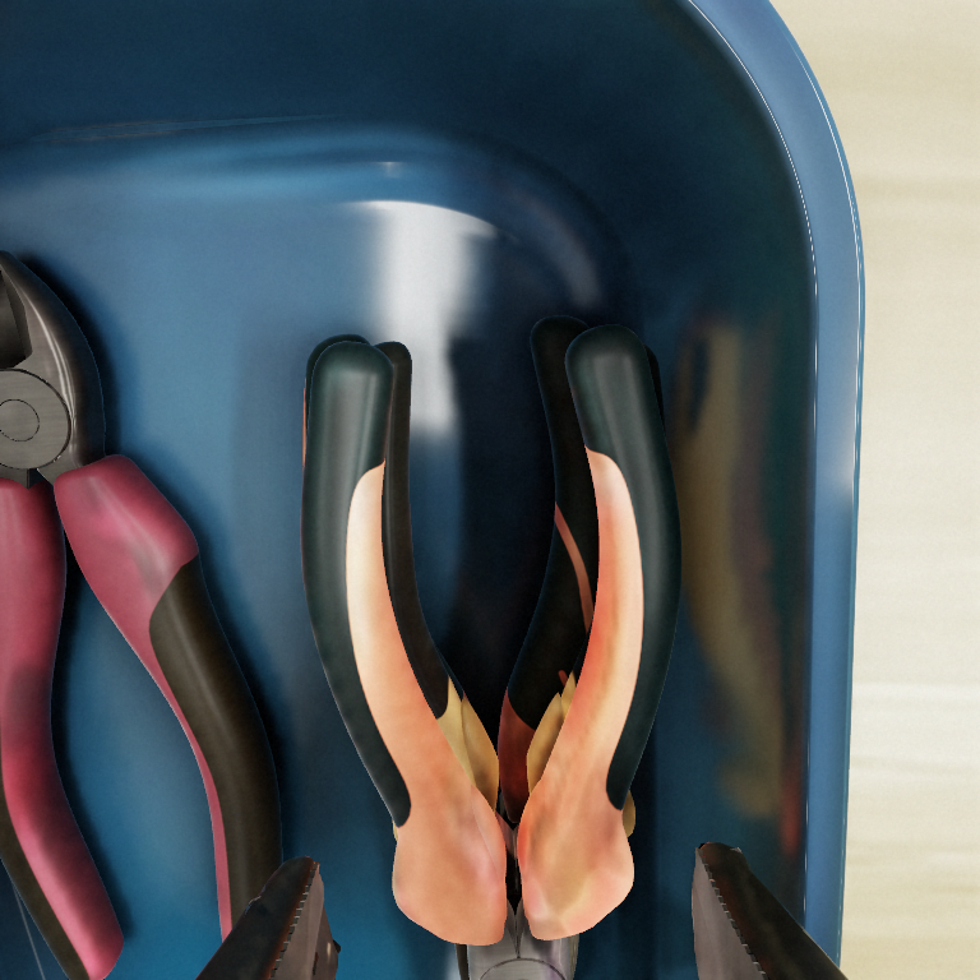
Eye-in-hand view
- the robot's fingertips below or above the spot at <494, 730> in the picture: below
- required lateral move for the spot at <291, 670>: left
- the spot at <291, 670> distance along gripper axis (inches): 2
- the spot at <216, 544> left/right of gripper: left
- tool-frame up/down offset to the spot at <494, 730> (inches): down by 1
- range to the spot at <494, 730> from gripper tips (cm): 6
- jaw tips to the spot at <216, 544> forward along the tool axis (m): 0.06
